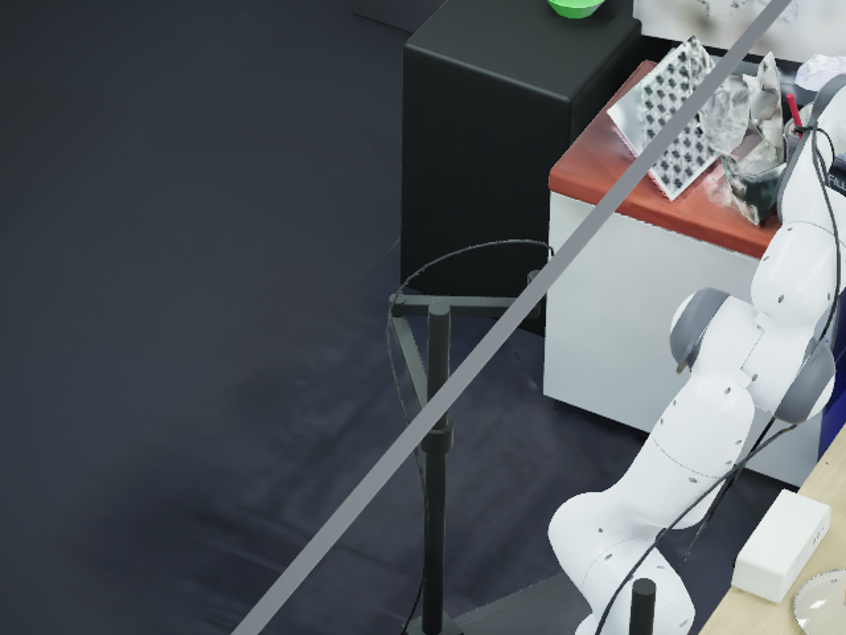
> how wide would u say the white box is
about 0.09 metres
